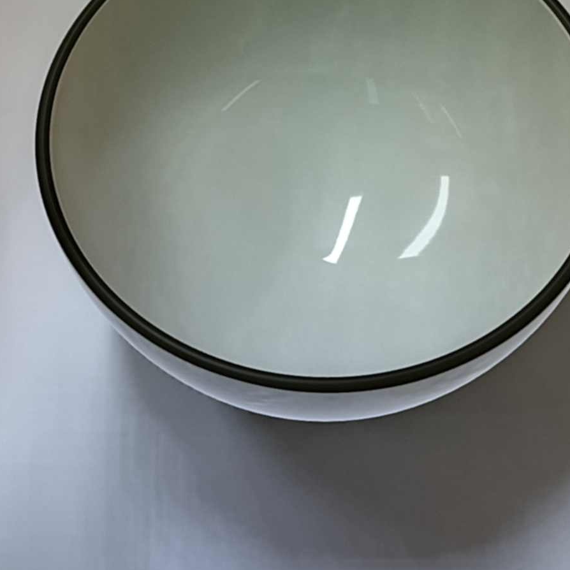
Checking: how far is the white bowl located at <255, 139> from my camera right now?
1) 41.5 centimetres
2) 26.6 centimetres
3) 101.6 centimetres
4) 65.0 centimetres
1
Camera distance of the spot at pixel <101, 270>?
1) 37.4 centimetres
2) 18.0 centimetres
1
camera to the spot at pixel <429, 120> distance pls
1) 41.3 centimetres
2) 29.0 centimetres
1
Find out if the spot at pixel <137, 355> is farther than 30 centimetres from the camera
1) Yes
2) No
1
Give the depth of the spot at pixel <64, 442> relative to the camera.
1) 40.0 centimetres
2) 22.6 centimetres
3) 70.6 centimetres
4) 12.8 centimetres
1
